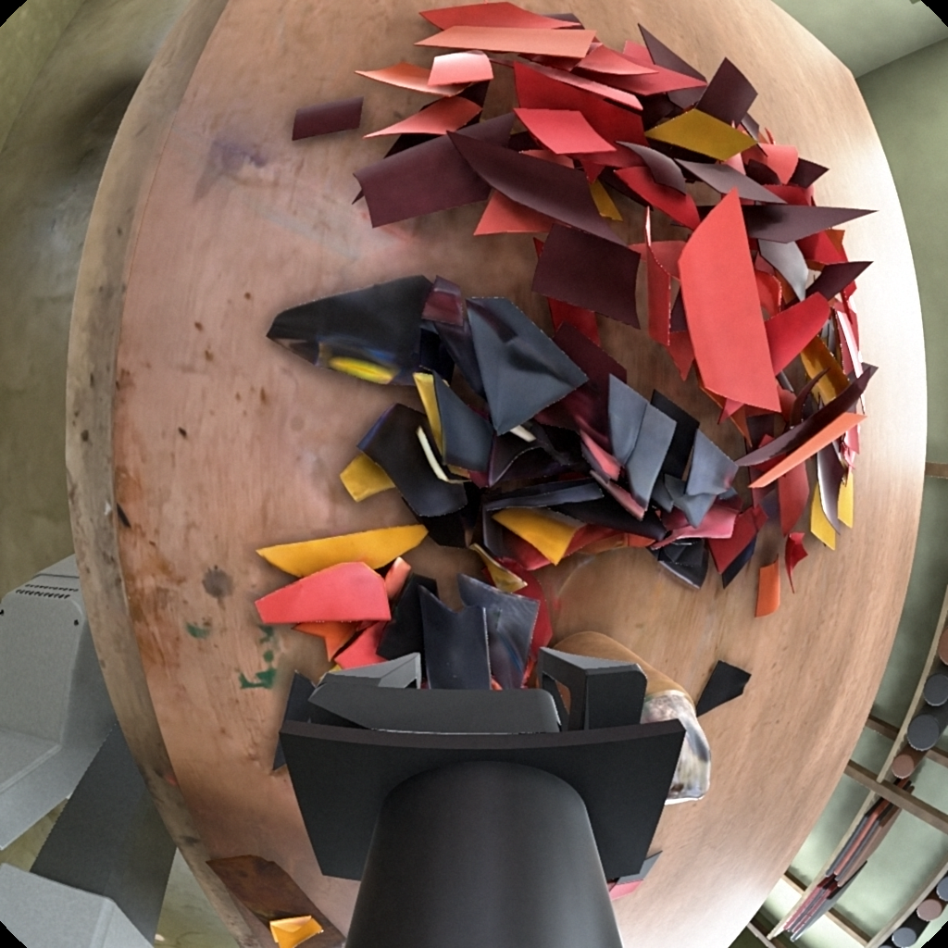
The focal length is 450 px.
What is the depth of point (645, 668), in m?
0.206
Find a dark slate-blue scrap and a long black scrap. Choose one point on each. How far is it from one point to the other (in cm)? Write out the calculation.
Dark slate-blue scrap: at (517, 376), depth: about 20.9 cm
Long black scrap: at (457, 650), depth: about 22.4 cm
Gap in the image plane: about 14.2 cm
Depth gap = 22.4 - 20.9 = 1.5 cm
Distance = sqrt(gap in the image plane^2 + depth gap^2) = sqrt(14.2^2 + 1.5^2) = 14.3 cm
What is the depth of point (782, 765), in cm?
38.6
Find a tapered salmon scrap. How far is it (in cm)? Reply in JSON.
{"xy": [351, 602], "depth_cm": 21.7}
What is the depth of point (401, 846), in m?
0.069
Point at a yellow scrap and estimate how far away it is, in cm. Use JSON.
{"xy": [547, 530], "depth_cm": 23.6}
